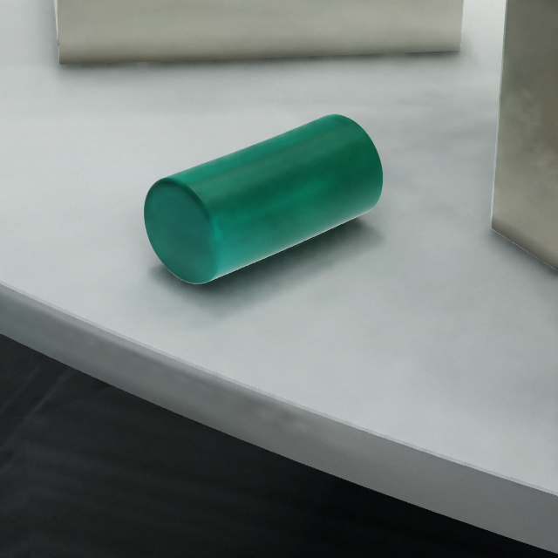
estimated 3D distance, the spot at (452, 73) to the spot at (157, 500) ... 40.3 in
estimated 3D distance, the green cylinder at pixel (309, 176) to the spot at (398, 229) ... 1.5 in
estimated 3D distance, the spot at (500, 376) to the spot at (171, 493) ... 46.0 in
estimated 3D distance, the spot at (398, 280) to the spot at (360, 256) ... 0.6 in
